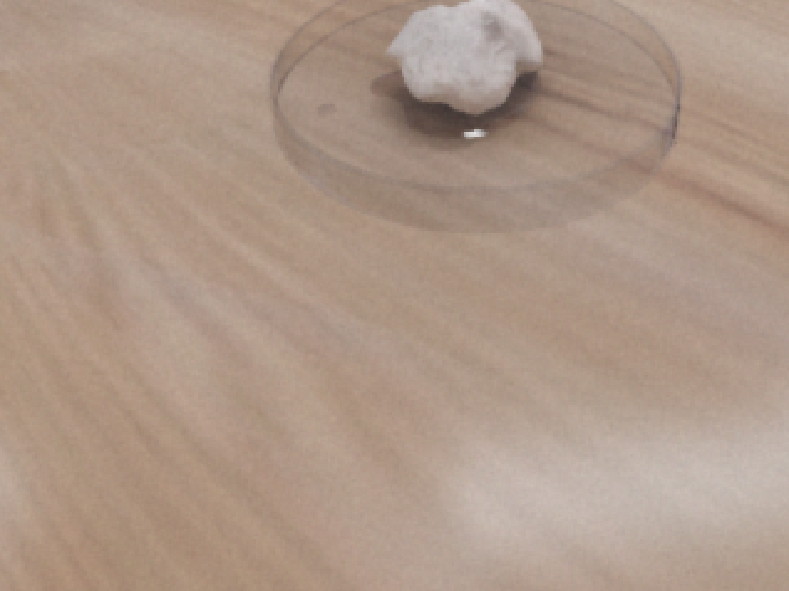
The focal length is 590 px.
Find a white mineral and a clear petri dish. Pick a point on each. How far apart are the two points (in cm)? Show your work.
White mineral: at (485, 48), depth ≈ 10.9 cm
Clear petri dish: at (373, 142), depth ≈ 11.7 cm
Difference across the image ≈ 2.8 cm
Depth difference = 11.7 − 10.9 = 0.8 cm
Distance = √(difference across the image² + depth difference²) = √(2.8² + 0.8²) = 2.9 cm
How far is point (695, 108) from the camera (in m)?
0.114
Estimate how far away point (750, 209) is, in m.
0.092
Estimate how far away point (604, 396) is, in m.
0.074
